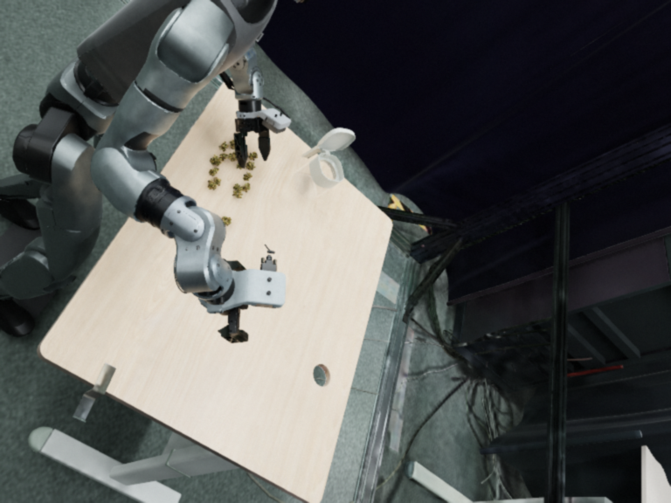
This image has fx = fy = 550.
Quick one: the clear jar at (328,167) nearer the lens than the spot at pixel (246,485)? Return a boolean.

true

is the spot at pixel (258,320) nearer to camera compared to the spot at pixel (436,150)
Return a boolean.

true

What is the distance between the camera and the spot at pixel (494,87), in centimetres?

223 cm

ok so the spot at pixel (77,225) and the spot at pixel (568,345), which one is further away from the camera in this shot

the spot at pixel (568,345)

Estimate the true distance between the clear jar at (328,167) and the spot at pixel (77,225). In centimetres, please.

61 cm

